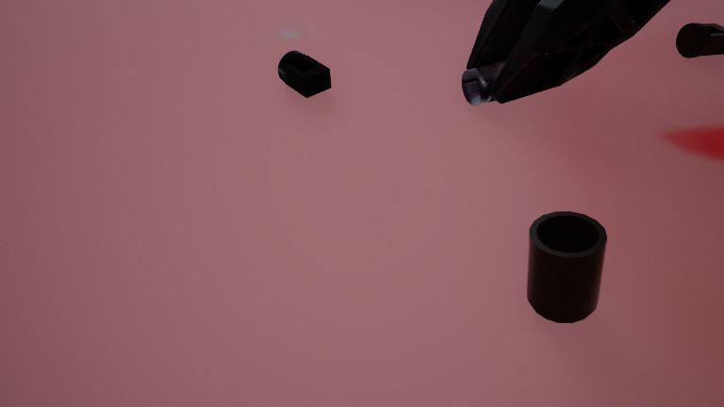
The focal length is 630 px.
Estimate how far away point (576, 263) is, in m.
0.119
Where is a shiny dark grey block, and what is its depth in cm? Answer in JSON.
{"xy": [474, 83], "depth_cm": 19.4}
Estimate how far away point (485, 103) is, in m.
0.197
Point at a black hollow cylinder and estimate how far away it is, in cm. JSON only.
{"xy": [556, 283], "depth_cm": 12.3}
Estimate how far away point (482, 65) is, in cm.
20.0
